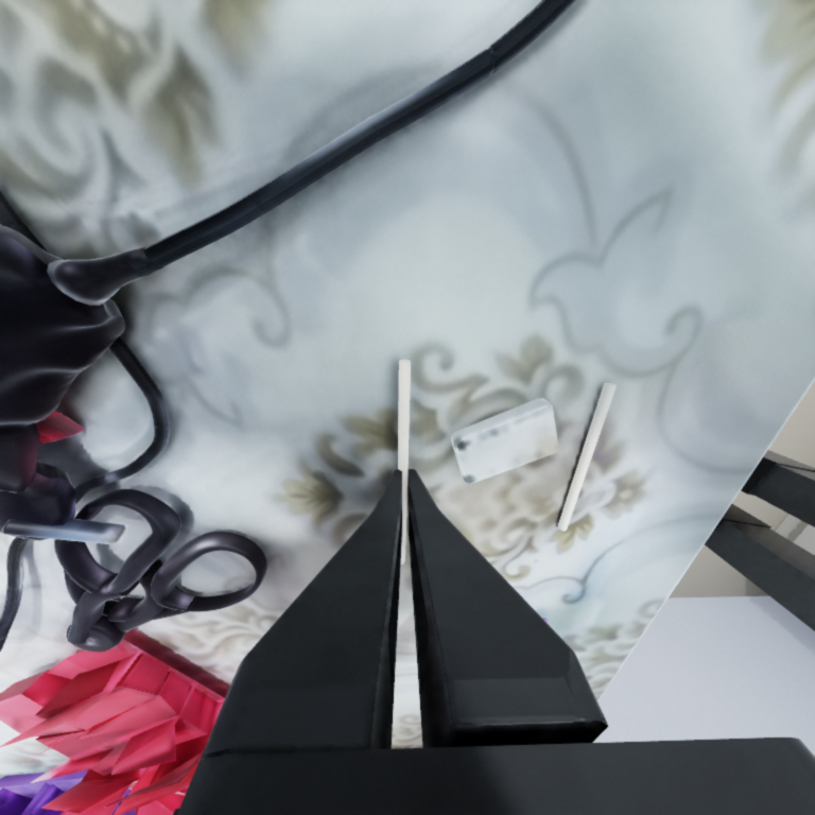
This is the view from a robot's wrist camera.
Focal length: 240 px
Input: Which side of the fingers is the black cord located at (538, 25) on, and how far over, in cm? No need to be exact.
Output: Roughly 3 cm to the right for the black cord located at (538, 25).
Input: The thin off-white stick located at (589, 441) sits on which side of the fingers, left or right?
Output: That's right.
